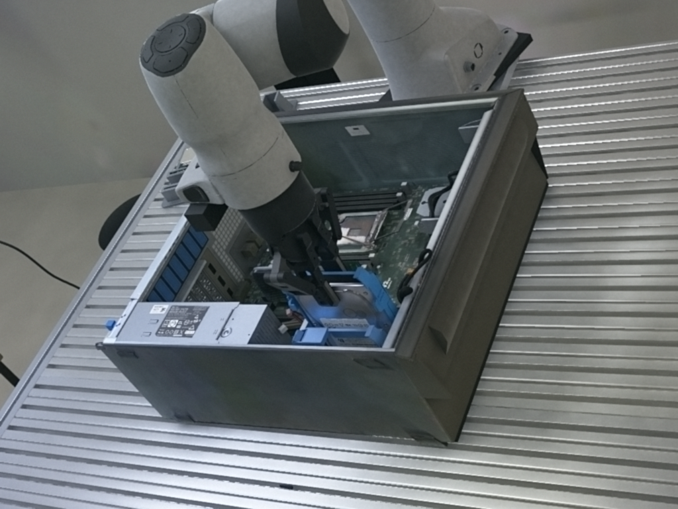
- How far from the camera would you say the spot at pixel <118, 419> is?
- 155 cm.
- how far between the cable at <405, 289> and the spot at pixel <118, 419>
- 56 cm.
- What's the depth to the cable at <405, 289>?
- 119 cm.
- distance from camera to the spot at pixel <261, 220>?
- 108 cm.
- Of the two, the spot at pixel <144, 401> and the blue drive caddy at <313, 338>, which is closest to the camera?
- The blue drive caddy at <313, 338>.
- For this image, determine the depth of the spot at pixel <236, 371>.
- 131 cm.
- The spot at pixel <561, 173> — depth?
- 149 cm.
- The spot at pixel <357, 57> closer than 200 cm to the lens?
- No.
